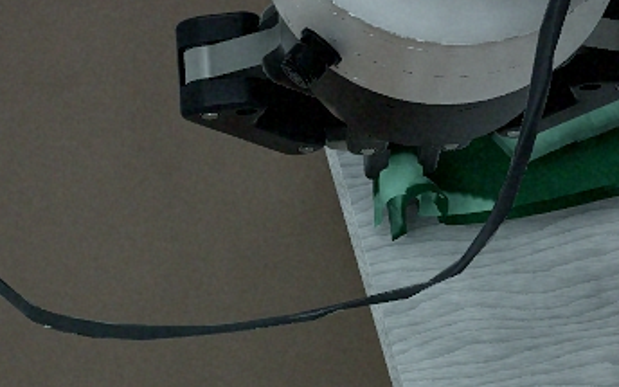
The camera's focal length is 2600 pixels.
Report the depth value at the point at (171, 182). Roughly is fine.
93 centimeters.

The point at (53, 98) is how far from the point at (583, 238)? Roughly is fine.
24 centimeters.

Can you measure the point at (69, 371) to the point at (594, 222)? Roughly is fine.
19 centimeters.

